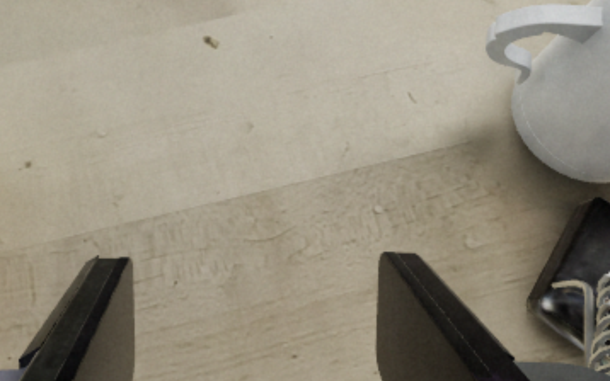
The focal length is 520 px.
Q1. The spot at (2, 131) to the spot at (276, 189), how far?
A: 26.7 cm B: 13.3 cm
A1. B

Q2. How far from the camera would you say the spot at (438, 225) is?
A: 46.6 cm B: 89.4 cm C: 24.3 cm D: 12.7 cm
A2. C

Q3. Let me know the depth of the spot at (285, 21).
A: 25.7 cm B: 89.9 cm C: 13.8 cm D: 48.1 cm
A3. A

